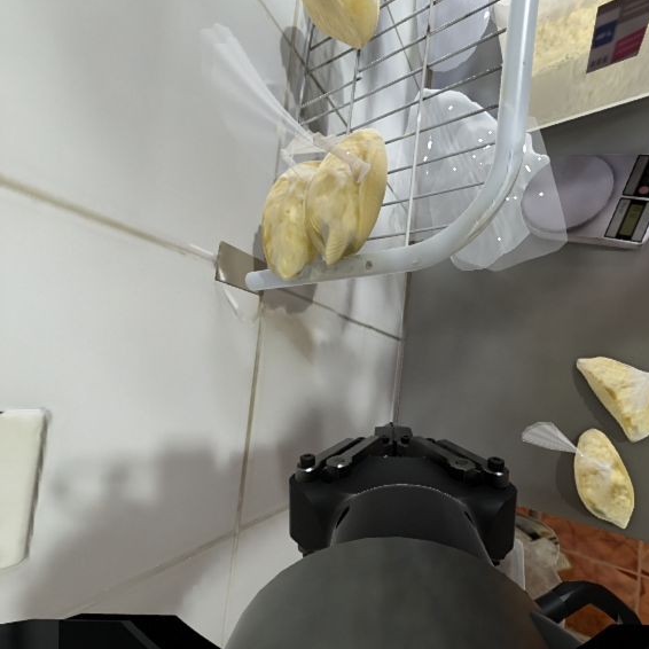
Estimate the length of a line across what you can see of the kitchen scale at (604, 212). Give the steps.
Actual span ≈ 17.1 cm
Edges: (616, 153), (616, 246)
Apparent span = 246 - 153 = 93 px
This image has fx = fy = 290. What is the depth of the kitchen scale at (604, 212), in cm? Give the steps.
Distance = focal length · actual span / apparent span = 290 · 17.1 / 93 = 53.3 cm
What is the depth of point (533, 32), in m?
0.225
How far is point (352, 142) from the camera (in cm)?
26.0
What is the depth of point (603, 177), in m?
0.534
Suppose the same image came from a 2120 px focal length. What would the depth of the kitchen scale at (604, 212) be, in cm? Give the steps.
Distance = focal length · actual span / apparent span = 2120 · 17.1 / 93 = 389.8 cm
